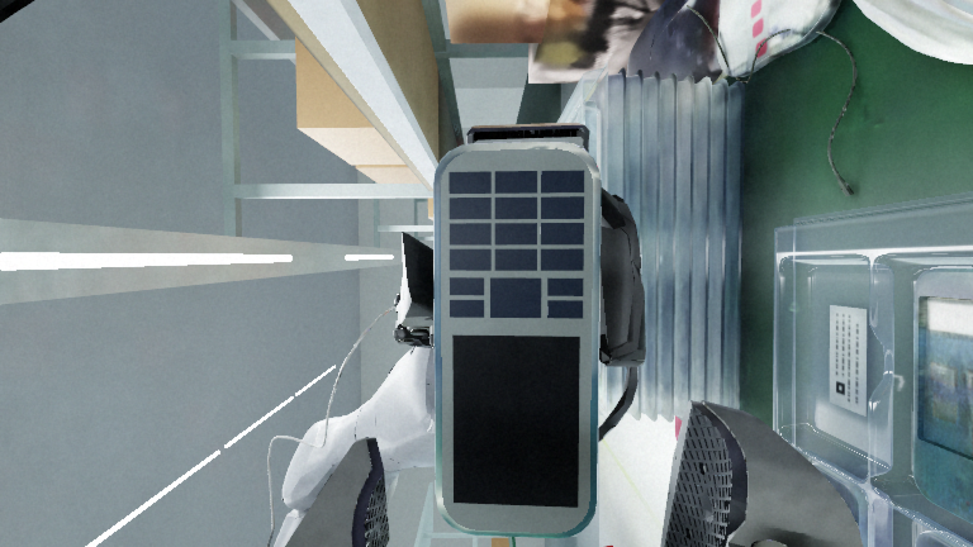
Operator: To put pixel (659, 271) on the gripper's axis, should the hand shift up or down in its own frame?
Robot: down
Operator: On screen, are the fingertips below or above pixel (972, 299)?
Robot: below
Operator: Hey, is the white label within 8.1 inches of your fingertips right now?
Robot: no
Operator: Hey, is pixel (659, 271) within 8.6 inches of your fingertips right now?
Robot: no
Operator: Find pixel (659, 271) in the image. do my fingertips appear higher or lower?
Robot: lower
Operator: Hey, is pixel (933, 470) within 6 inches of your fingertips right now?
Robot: no
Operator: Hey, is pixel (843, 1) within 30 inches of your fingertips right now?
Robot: yes
